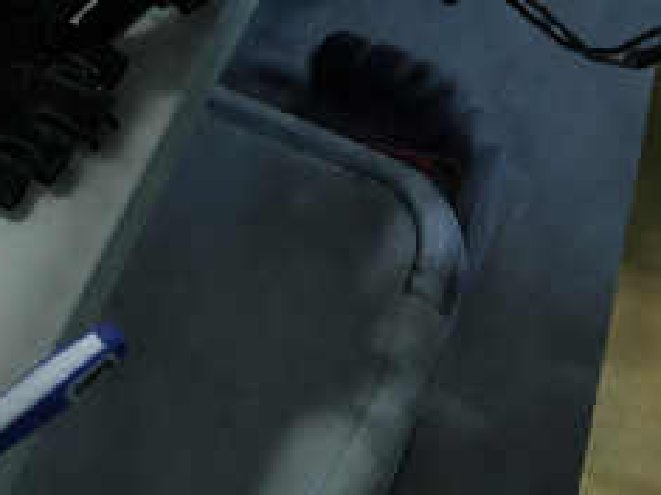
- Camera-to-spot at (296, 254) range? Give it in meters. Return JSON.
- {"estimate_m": 2.71}
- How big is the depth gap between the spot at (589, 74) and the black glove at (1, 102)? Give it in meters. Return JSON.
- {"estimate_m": 1.13}
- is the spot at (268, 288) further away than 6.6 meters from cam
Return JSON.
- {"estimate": false}
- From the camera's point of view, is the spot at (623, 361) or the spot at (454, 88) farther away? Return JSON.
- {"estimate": "spot at (454, 88)"}
